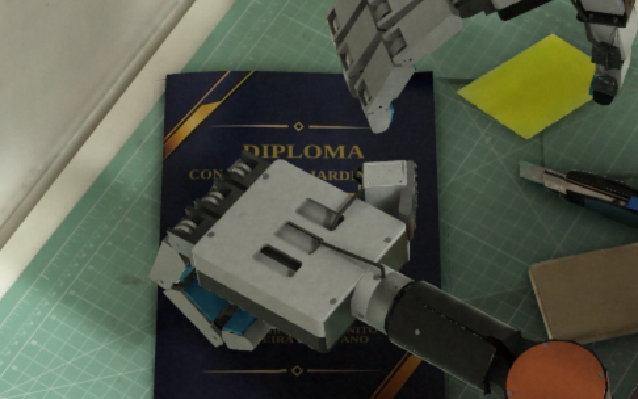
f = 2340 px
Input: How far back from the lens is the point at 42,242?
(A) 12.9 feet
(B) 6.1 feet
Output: B
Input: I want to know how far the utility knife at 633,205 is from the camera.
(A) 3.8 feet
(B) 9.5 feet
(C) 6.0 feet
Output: C
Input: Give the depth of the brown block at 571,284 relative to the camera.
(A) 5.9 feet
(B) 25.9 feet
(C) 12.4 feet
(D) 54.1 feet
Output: A
